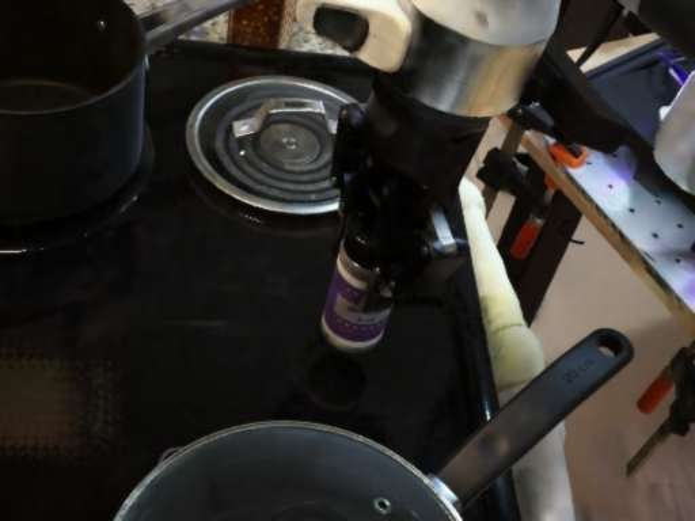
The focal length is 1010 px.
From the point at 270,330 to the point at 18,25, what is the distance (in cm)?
33.3

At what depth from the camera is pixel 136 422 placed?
26.90 inches

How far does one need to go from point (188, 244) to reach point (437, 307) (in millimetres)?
204

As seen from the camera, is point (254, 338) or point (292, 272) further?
point (292, 272)

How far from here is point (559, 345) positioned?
2.01 metres

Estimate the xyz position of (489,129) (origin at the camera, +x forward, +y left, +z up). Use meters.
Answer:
(2.432, -0.341, 0.315)

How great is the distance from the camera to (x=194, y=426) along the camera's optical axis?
68.9 centimetres

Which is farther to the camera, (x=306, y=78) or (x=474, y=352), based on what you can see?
(x=306, y=78)

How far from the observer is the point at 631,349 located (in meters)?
0.66

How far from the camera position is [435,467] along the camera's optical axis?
0.70 metres

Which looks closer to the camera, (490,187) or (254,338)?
(254,338)

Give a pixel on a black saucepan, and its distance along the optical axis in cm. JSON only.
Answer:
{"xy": [482, 461], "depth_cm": 60.1}

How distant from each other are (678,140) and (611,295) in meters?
1.06

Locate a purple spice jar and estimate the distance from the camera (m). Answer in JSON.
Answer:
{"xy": [356, 335], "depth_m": 0.702}

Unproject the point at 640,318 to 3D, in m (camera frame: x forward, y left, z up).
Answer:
(2.098, -0.607, -0.120)

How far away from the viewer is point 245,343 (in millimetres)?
743

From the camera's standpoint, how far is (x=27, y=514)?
2.055 ft

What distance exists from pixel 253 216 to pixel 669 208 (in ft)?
1.80

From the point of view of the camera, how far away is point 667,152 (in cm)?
112.1
